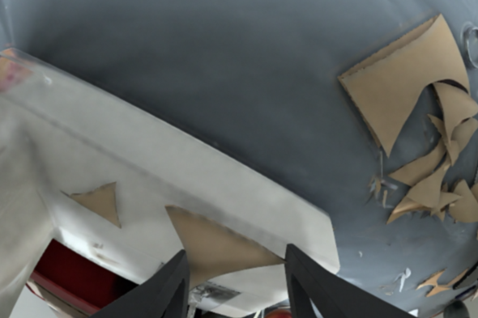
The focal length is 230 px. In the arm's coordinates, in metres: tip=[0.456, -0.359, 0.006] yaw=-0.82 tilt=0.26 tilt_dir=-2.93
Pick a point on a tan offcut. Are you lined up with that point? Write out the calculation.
Tan offcut: pixel (420, 191)
Where the gripper would land: (249, 157)
Error right in the picture ≈ 0.168 m
Error up in the picture ≈ -0.017 m
Picture right, in the arm's axes = (cos(yaw), sin(yaw)) = (cos(-0.82), sin(-0.82)) = (0.682, -0.731)
Picture up, in the arm's axes = (-sin(yaw), cos(yaw)) = (0.731, 0.682)
Move = error right × picture right + error up × picture up = 0.168 × (0.682, -0.731) + (-0.017) × (0.731, 0.682) = (0.102, -0.134) m
Goal = tip + move = (0.456, -0.359) + (0.102, -0.134) = (0.558, -0.493) m
Distance to move = √(0.102² + (-0.134)²) = 0.168 m
Lined up (within 0.02 m)? 0.168 ≥ 0.02, so no
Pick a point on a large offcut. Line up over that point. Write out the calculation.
Large offcut: pixel (403, 70)
Where the gripper would land: (249, 157)
Error right in the picture ≈ 0.104 m
Error up in the picture ≈ 0.085 m
Picture right, in the arm's axes = (cos(yaw), sin(yaw)) = (cos(-0.82), sin(-0.82)) = (0.682, -0.731)
Picture up, in the arm's axes = (-sin(yaw), cos(yaw)) = (0.731, 0.682)
Move = error right × picture right + error up × picture up = 0.104 × (0.682, -0.731) + 0.085 × (0.731, 0.682) = (0.133, -0.018) m
Goal = tip + move = (0.456, -0.359) + (0.133, -0.018) = (0.589, -0.377) m
Distance to move = √(0.133² + (-0.018)²) = 0.134 m
Already lined up (within 0.02 m)? 0.134 ≥ 0.02, so no
